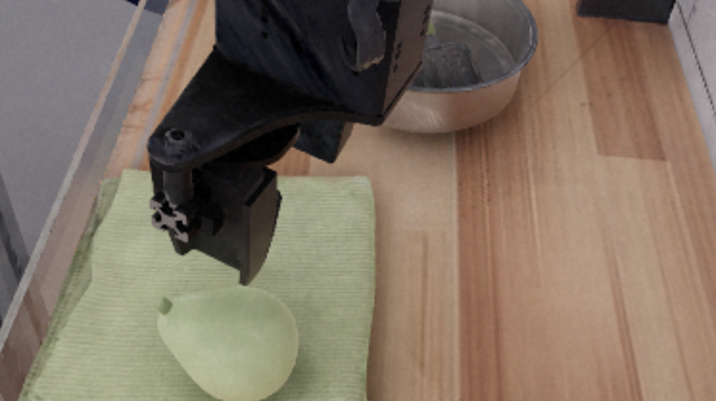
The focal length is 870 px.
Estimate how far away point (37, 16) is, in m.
1.307
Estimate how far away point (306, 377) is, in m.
0.276
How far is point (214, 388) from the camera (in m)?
0.255
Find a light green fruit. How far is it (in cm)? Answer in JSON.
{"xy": [223, 348], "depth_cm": 24.9}
